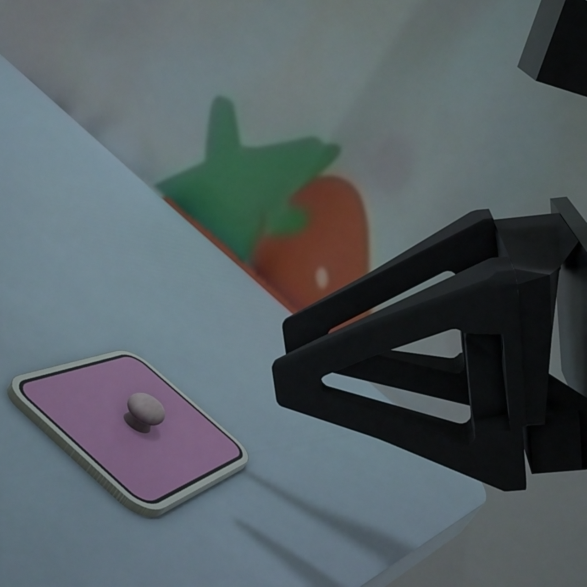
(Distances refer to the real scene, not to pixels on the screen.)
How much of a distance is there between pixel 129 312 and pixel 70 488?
13.6 cm

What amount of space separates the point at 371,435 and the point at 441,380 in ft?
0.149

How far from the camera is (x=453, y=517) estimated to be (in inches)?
17.77

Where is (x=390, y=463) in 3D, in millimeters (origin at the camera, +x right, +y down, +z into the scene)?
(42, 73, 461)

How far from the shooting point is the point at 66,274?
0.430m

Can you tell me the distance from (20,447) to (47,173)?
0.232 meters

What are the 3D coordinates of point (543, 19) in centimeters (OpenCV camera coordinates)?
(7.3, -8.0, 31.5)

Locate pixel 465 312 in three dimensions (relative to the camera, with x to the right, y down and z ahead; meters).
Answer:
(0.049, 0.005, 0.305)

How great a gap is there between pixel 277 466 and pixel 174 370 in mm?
55

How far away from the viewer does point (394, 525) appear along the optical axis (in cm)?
41.2

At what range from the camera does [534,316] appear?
0.985 feet

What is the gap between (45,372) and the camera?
34.9cm

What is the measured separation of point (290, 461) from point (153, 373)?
62 millimetres

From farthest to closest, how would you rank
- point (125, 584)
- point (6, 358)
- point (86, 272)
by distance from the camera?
point (86, 272)
point (6, 358)
point (125, 584)

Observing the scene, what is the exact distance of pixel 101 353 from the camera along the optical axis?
39.0 centimetres

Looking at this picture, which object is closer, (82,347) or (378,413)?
(378,413)

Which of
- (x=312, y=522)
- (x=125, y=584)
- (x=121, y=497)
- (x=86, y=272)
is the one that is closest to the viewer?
(x=125, y=584)

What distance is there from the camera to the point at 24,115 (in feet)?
1.868

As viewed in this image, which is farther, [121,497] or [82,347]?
[82,347]

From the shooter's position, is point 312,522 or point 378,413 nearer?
point 378,413

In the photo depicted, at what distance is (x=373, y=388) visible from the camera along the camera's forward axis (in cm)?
52.8

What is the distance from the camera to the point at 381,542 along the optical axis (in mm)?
393

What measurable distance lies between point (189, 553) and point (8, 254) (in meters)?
0.156
